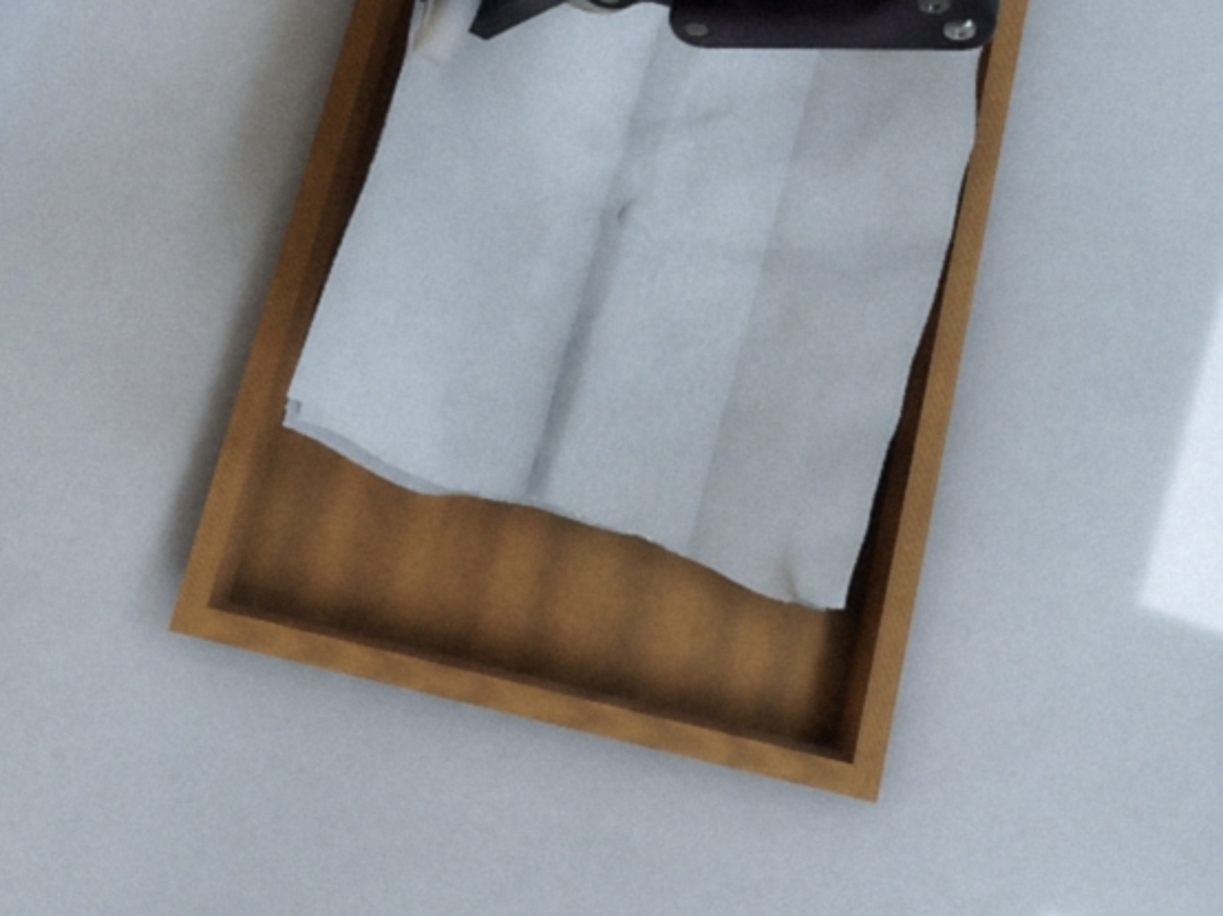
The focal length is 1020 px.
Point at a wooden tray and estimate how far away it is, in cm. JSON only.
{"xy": [312, 652], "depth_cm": 26.5}
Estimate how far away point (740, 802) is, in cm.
28.7
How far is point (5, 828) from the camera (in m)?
0.280
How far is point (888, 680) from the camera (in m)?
0.269
